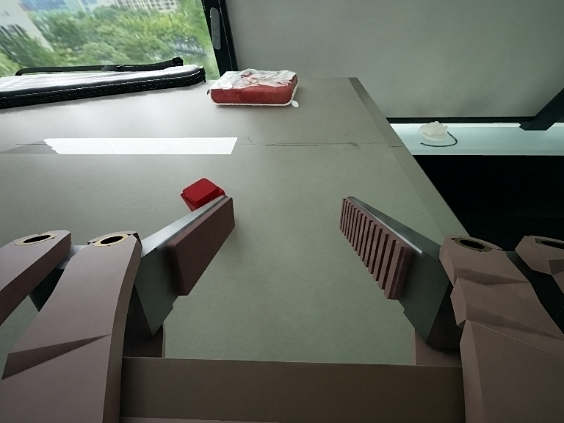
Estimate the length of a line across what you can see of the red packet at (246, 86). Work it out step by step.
True span ≈ 20.0 cm
Edges: (211, 86), (296, 88)
Apparent span = √((296 − 211)² + (88 − 86)²) = 85 px
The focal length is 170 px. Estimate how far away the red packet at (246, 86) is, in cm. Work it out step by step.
Distance from the camera = focal length × true span / apparent span = 170 × 20.0 / 85 = 40.0 cm
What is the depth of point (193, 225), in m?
0.064
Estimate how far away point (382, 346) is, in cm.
12.6
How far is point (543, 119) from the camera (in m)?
0.824
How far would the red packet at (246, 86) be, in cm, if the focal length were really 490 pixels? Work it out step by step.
Distance from the camera = focal length × true span / apparent span = 490 × 20.0 / 85 = 115.3 cm
